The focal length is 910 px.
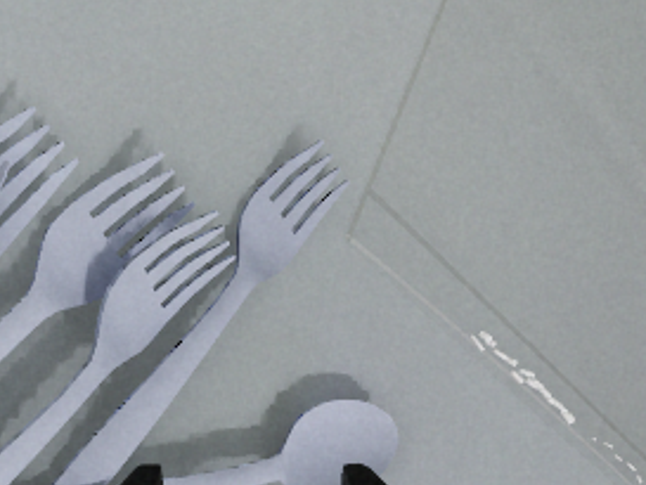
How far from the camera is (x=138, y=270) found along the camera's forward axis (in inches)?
9.04

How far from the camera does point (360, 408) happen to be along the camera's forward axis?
0.287 meters

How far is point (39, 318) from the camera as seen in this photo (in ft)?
0.684

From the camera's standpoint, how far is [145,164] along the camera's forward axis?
0.772 ft

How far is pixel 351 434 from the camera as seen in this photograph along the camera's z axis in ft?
0.948

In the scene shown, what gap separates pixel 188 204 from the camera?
24.3 cm

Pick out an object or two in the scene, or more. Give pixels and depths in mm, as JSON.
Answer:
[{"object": "white plastic spoon", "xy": [323, 427], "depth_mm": 280}, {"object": "clear plastic bag", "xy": [611, 266], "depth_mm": 415}]

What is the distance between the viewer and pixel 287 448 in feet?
0.867
